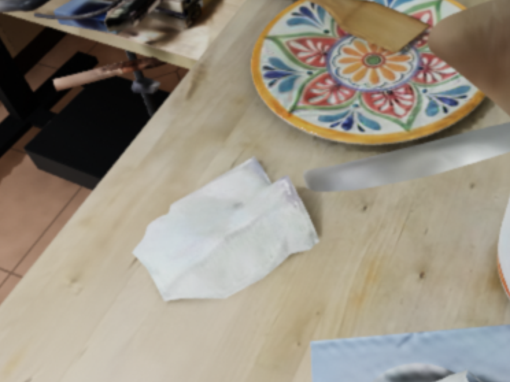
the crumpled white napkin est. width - 5.6 in
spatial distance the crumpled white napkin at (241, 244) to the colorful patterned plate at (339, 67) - 9.7 in
